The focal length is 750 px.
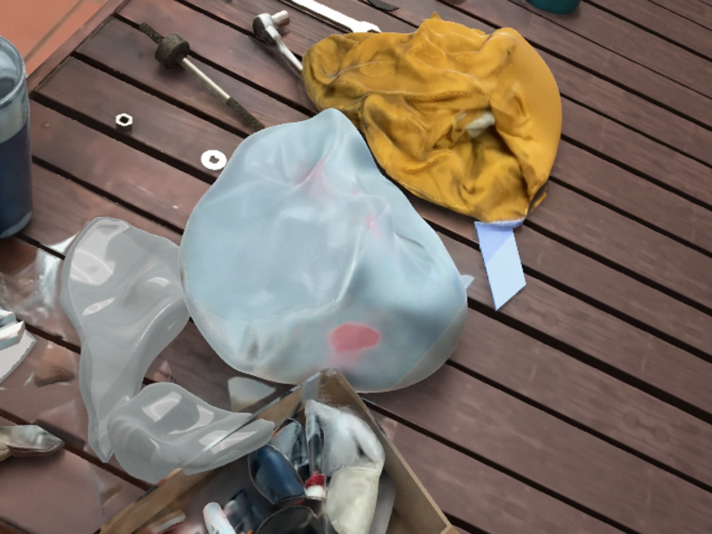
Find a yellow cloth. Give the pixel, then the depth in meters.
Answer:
(423, 101), 0.782 meters

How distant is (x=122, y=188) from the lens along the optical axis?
0.706 m

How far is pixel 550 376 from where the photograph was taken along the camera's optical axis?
27.96 inches

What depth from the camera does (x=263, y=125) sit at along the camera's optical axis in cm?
77.8

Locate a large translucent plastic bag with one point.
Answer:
(306, 199)

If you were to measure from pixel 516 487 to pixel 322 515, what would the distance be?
0.636 feet

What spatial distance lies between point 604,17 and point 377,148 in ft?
1.619

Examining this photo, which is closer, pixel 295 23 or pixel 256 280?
pixel 256 280

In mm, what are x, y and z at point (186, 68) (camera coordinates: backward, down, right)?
(-784, -208, -178)

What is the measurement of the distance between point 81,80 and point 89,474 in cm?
40.7

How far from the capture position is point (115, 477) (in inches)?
22.31

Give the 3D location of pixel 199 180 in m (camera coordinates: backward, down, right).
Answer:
(-0.732, -0.084, -0.153)

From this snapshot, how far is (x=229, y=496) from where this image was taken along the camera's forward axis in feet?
1.856

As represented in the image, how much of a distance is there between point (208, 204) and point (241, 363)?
12.1 cm

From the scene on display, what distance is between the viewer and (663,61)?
102.9 cm

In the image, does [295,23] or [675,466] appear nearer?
[675,466]

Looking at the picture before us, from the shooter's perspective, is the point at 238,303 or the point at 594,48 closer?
the point at 238,303

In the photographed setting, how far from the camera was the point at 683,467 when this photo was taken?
69.3 cm

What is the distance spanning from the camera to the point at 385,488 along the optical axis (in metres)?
0.574
